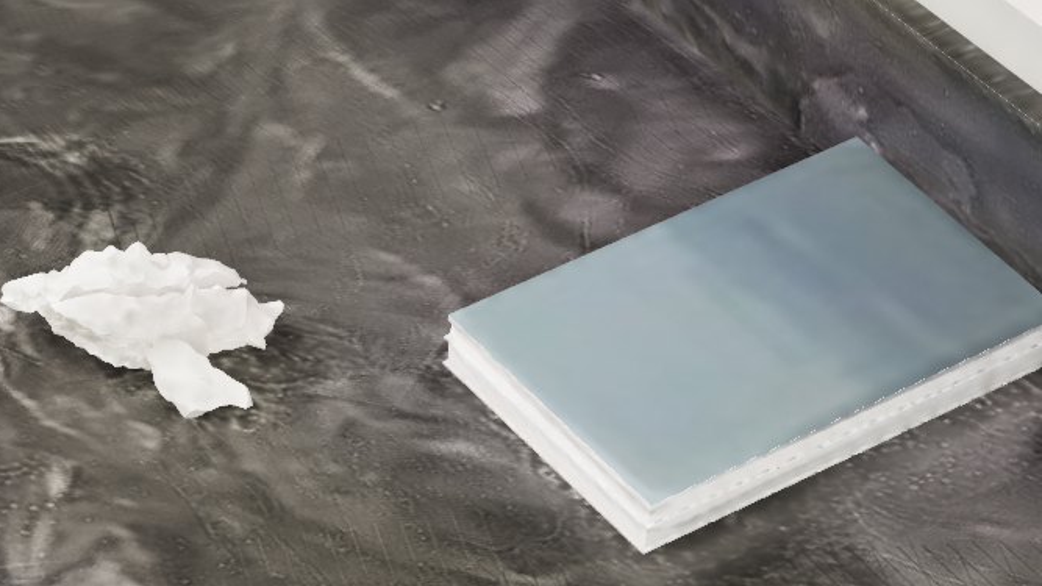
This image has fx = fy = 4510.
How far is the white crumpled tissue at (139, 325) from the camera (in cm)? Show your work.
True span ≈ 6.1 cm
Edges: (114, 367), (184, 254)
Span in the image = √((184 - 114)² + (367 - 254)²) = 133 px
Depth = focal length · true span / span in the image = 4510 · 6.1 / 133 = 206.8 cm
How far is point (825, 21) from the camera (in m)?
2.068
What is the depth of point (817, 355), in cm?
195.0
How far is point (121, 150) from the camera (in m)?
2.105
